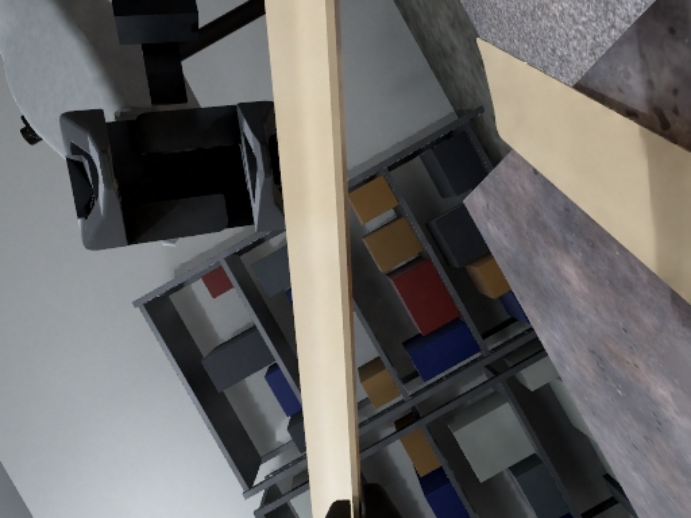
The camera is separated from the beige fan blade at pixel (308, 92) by 13.4 centimeters.
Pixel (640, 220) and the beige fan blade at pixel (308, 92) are 32.1 centimeters apart.
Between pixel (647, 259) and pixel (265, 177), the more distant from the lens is pixel (647, 259).
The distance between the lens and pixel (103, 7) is 44.7 centimeters.
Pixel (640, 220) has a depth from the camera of 38.3 centimeters.
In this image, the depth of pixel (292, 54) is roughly 15.4 centimeters.
